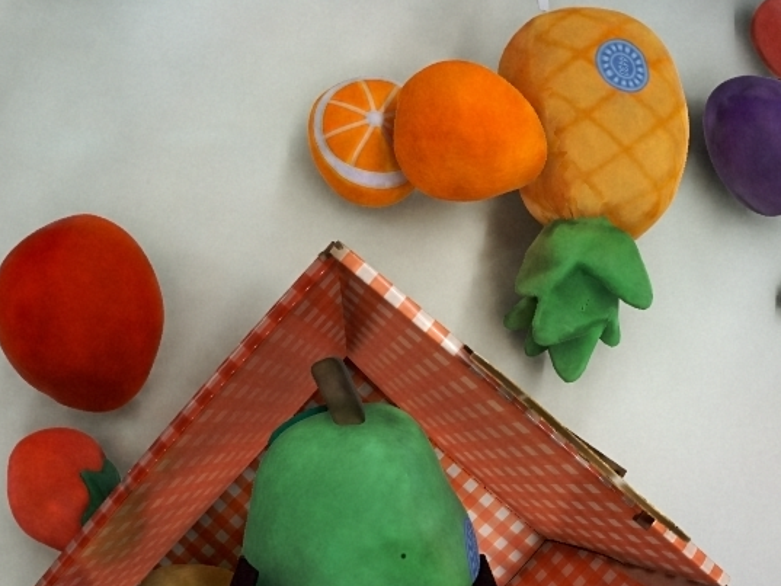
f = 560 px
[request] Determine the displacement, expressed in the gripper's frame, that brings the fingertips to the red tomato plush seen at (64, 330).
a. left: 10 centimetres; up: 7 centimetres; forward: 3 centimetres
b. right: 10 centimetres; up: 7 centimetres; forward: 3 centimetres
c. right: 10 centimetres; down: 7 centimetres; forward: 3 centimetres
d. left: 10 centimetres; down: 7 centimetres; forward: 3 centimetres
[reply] a
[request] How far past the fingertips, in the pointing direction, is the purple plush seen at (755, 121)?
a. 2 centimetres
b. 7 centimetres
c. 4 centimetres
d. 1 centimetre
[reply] b
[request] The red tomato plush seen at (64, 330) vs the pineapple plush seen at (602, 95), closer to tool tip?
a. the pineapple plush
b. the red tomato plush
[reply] b
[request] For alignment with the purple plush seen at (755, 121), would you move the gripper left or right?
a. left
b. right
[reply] b
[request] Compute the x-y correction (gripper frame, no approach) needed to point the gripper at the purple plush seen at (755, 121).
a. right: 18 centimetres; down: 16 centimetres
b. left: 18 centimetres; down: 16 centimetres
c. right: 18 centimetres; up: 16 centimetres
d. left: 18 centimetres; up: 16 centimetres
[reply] c
